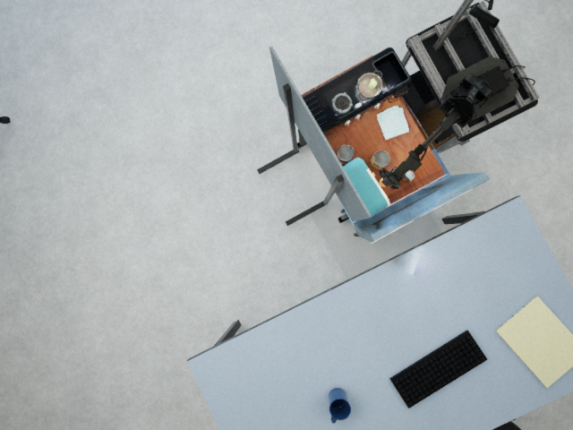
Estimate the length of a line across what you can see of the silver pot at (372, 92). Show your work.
Actual span ≈ 9.9 cm
Endpoints: (357, 85), (382, 85)
Apparent span = 382 − 357 = 25 px
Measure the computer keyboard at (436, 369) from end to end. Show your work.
Actual span ≈ 35.4 cm
Endpoints: (399, 393), (477, 344)
Apparent span = √((477 − 399)² + (393 − 344)²) = 92 px
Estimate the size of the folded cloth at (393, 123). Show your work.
Actual span ≈ 12.0 cm
Endpoints: (388, 108), (397, 135)
Apparent span = √((397 − 388)² + (135 − 108)²) = 28 px
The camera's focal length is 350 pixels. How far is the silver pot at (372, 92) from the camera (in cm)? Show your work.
Distance from the camera = focal length × actual span ÷ apparent span = 350 × 9.9 ÷ 25 = 138.6 cm
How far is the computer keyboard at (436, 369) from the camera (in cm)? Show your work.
Distance from the camera = focal length × actual span ÷ apparent span = 350 × 35.4 ÷ 92 = 134.7 cm
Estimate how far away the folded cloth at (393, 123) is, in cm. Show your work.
Distance from the camera = focal length × actual span ÷ apparent span = 350 × 12.0 ÷ 28 = 150.0 cm
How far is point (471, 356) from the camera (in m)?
1.338
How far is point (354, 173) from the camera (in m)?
1.292
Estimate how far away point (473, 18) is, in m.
1.421
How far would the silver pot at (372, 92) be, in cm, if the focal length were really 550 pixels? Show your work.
Distance from the camera = focal length × actual span ÷ apparent span = 550 × 9.9 ÷ 25 = 217.8 cm
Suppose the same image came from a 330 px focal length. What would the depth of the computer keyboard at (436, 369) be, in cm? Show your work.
Distance from the camera = focal length × actual span ÷ apparent span = 330 × 35.4 ÷ 92 = 127.0 cm
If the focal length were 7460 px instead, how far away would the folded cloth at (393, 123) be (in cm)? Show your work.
Distance from the camera = focal length × actual span ÷ apparent span = 7460 × 12.0 ÷ 28 = 3197.1 cm
